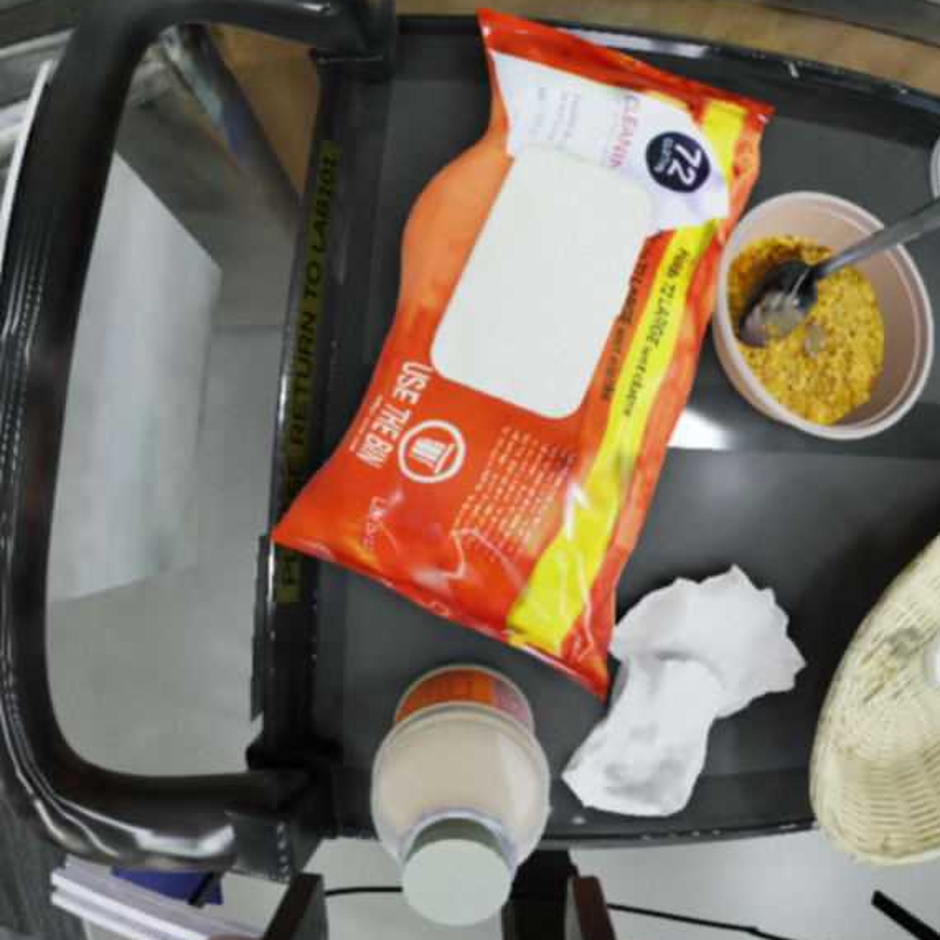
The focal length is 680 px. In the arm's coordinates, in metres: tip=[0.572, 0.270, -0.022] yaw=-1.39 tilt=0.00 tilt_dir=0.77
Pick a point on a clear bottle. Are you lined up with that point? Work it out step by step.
Clear bottle: at (444, 762)
Going straight down, the gripper lands at: (448, 878)
Error right in the picture ≈ -0.002 m
Error up in the picture ≈ 0.021 m
Picture right, in the arm's axes = (cos(yaw), sin(yaw)) = (cos(-1.39), sin(-1.39)) = (0.180, -0.984)
Picture up, in the arm's axes = (-sin(yaw), cos(yaw)) = (0.984, 0.180)
Move = error right × picture right + error up × picture up = -0.002 × (0.180, -0.984) + 0.021 × (0.984, 0.180) = (0.020, 0.006) m
New position = tip + move = (0.572, 0.270) + (0.020, 0.006) = (0.592, 0.276) m
Length of the move = √(0.020² + 0.006²) = 0.021 m
Lined up (within 0.02 m)? 0.021 ≥ 0.02, so no
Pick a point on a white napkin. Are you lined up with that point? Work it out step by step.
White napkin: at (728, 627)
Going straight down, the gripper lands at: (448, 878)
Error right in the picture ≈ 0.120 m
Error up in the picture ≈ 0.043 m
Picture right, in the arm's axes = (cos(yaw), sin(yaw)) = (cos(-1.39), sin(-1.39)) = (0.180, -0.984)
Picture up, in the arm's axes = (-sin(yaw), cos(yaw)) = (0.984, 0.180)
Move = error right × picture right + error up × picture up = 0.120 × (0.180, -0.984) + 0.043 × (0.984, 0.180) = (0.064, -0.110) m
New position = tip + move = (0.572, 0.270) + (0.064, -0.110) = (0.636, 0.160) m
Length of the move = √(0.064² + (-0.110)²) = 0.127 m
Lined up (within 0.02 m)? 0.127 ≥ 0.02, so no
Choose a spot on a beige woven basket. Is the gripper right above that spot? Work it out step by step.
Beige woven basket: at (884, 729)
Going straight down, the gripper lands at: (448, 878)
Error right in the picture ≈ 0.219 m
Error up in the picture ≈ -0.024 m, ignoring height (the point only appears above the landing spot because of the viewpoint)
Picture right, in the arm's axes = (cos(yaw), sin(yaw)) = (cos(-1.39), sin(-1.39)) = (0.180, -0.984)
Picture up, in the arm's axes = (-sin(yaw), cos(yaw)) = (0.984, 0.180)
Move = error right × picture right + error up × picture up = 0.219 × (0.180, -0.984) + (-0.024) × (0.984, 0.180) = (0.016, -0.220) m
New position = tip + move = (0.572, 0.270) + (0.016, -0.220) = (0.588, 0.050) m
Length of the move = √(0.016² + (-0.220)²) = 0.221 m
Lined up (within 0.02 m)? 0.221 ≥ 0.02, so no
